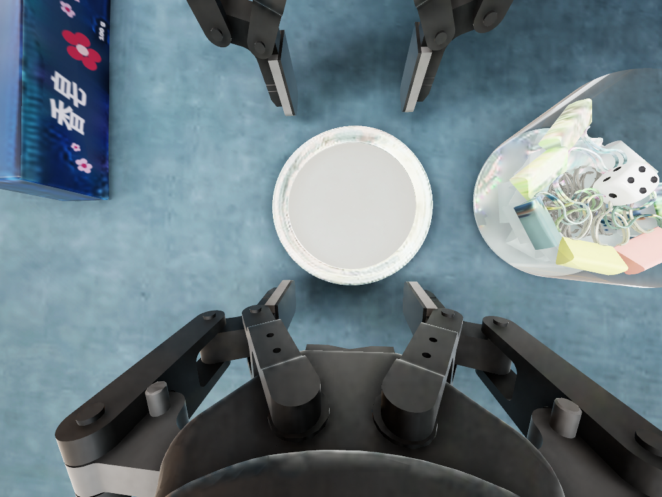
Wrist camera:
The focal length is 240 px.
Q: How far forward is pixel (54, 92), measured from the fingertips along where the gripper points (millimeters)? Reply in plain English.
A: Roughly 15mm.
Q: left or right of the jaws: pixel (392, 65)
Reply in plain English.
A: Looks like right.
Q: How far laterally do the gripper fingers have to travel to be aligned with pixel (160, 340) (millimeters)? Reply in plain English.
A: Around 137mm left.
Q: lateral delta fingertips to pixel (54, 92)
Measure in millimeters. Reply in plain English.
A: Looks like 183mm left.
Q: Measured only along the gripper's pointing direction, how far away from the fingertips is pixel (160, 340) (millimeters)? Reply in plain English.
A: 7mm from the fingertips.
